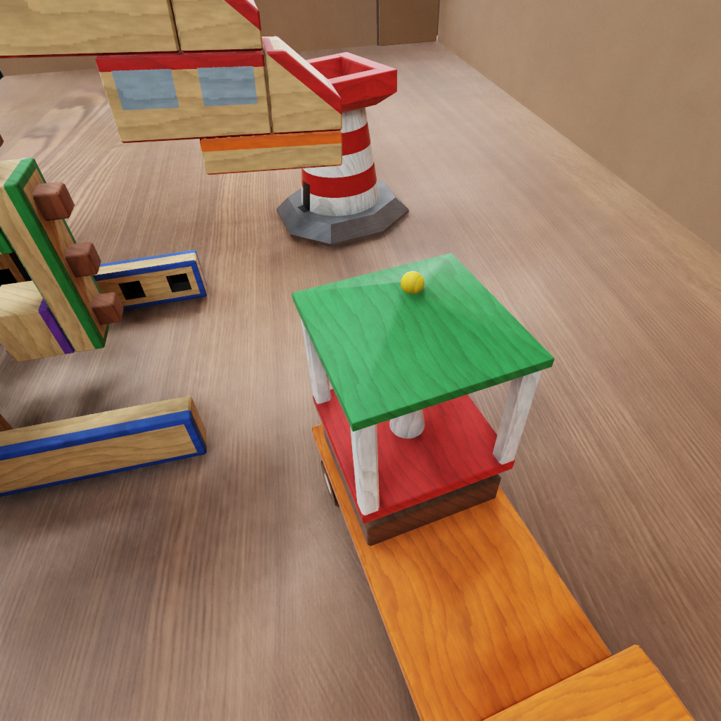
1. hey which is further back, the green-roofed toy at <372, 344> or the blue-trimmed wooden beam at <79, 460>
The blue-trimmed wooden beam, by depth.
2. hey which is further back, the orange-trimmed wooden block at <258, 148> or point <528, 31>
Point <528, 31>, by depth.
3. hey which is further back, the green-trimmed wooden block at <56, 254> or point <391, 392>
The green-trimmed wooden block at <56, 254>, by depth.
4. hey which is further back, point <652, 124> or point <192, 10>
Point <652, 124>, by depth.
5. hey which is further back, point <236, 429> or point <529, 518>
Point <236, 429>, by depth.
